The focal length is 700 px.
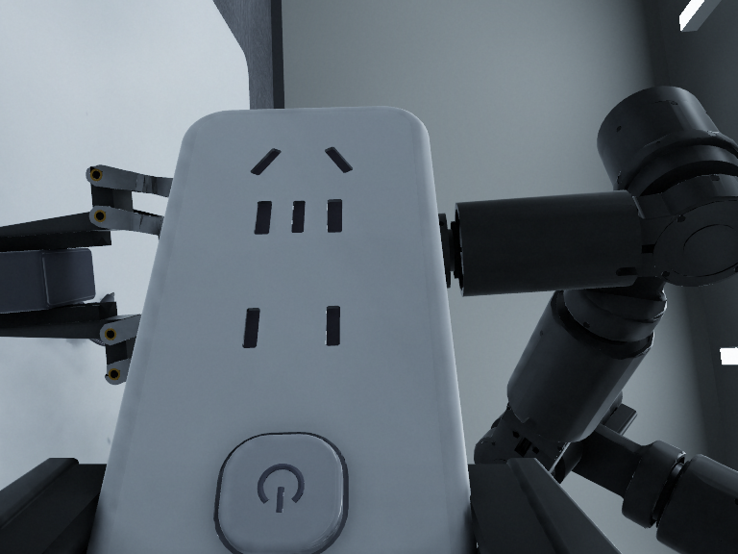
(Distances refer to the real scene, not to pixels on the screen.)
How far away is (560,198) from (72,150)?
13.95 inches

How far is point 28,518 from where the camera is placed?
0.284 feet

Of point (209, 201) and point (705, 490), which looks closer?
point (209, 201)

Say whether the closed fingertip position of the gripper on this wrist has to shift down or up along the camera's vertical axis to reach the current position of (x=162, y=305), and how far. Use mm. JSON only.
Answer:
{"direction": "up", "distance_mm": 34}

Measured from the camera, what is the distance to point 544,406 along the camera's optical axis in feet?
1.481

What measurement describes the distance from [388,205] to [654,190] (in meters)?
0.257

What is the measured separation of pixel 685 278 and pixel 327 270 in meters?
0.282

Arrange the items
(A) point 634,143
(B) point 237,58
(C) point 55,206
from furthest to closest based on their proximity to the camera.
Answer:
(B) point 237,58
(C) point 55,206
(A) point 634,143

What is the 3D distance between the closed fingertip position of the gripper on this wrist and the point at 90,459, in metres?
0.441

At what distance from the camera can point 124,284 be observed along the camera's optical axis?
1.882 feet

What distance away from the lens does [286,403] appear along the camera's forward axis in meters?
0.101

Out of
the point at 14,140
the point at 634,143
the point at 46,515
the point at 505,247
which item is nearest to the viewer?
the point at 46,515

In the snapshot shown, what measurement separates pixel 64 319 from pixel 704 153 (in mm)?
323

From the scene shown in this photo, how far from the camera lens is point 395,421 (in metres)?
0.098

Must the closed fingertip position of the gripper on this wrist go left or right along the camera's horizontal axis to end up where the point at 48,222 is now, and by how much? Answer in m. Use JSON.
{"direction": "left", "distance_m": 0.147}

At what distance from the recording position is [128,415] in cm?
10.0

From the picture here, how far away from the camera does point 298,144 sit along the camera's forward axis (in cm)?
13.7

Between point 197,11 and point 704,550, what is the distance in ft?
2.475

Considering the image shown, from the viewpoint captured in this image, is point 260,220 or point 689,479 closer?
point 260,220

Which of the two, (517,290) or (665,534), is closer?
(517,290)

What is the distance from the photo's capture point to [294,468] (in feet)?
0.303

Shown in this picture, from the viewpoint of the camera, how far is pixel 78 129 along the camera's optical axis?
51.3 cm

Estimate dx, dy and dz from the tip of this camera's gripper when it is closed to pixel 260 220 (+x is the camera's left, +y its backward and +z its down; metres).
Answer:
(0.008, -0.016, -0.049)

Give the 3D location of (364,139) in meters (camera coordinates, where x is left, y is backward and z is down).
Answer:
(0.001, -0.138, -0.027)

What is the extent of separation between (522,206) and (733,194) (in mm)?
93

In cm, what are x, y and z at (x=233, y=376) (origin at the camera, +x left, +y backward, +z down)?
(2.0, -10.4, 1.5)

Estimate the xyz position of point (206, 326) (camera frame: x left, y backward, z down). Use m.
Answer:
(0.026, -0.109, 0.008)
